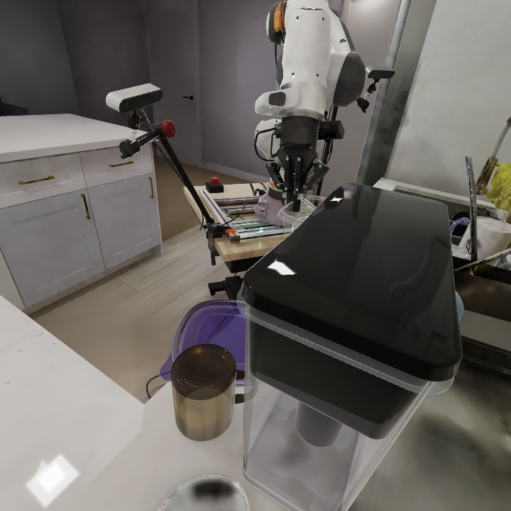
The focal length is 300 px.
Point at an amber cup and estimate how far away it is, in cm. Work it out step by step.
Location: (196, 367)
Edges: (207, 343), (207, 440)
Size in the image = 440 - 343 = 97 px
Actual size: about 11.0 cm
Depth = focal length * actual size / size in the image = 300 * 11.0 / 97 = 34.0 cm
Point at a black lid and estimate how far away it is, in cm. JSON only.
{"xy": [372, 274], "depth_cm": 20.5}
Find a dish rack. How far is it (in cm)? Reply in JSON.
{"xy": [485, 327], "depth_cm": 42.5}
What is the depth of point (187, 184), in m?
0.992
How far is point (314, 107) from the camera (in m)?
0.533
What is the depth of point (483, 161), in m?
1.230
